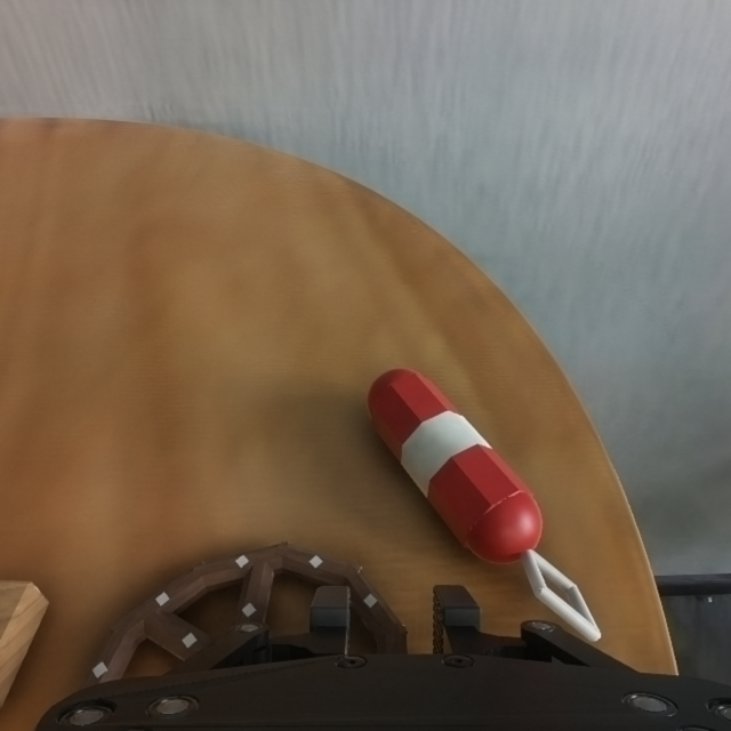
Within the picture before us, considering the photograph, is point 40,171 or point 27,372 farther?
point 40,171

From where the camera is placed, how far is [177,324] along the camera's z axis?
0.232 m

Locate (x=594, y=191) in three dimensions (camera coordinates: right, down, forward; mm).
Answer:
(175, -133, 441)

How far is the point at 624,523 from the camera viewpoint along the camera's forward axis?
0.169 m

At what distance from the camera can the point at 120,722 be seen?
68 millimetres

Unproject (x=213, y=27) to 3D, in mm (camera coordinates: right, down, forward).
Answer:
(-94, -208, 355)

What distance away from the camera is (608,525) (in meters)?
0.168

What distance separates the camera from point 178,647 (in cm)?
13.7

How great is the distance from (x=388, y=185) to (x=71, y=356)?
28.2cm

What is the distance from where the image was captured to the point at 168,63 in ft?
1.209

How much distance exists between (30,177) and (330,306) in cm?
20.8

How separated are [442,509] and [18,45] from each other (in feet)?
1.282

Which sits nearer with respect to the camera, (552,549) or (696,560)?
(552,549)

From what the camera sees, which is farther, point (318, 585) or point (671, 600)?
point (671, 600)

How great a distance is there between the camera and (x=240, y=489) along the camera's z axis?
0.580 ft

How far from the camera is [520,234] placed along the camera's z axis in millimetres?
465

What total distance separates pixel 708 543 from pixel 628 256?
567 mm
